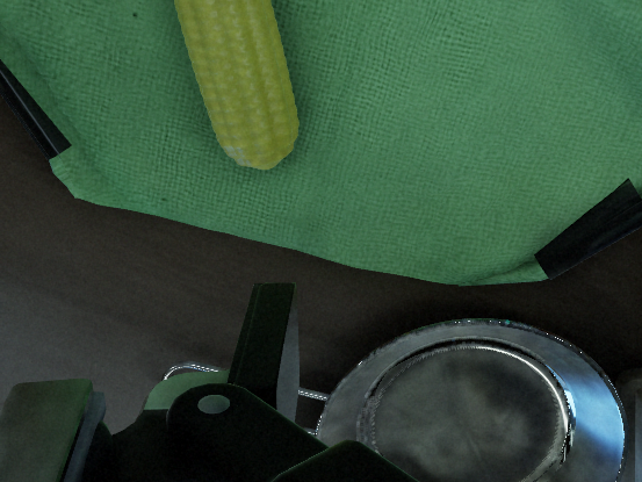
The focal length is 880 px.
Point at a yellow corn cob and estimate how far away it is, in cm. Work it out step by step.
Pixel: (244, 88)
Edge pixels: (199, 90), (286, 67)
Apparent size = √((286 − 199)² + (90 − 67)²) = 90 px
Physical size ≈ 3.1 cm
Distance from the camera = focal length × physical size ÷ apparent size = 880 × 3.1 ÷ 90 = 30.3 cm
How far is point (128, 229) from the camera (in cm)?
35.9
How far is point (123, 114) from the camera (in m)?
0.336
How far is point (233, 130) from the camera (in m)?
0.306
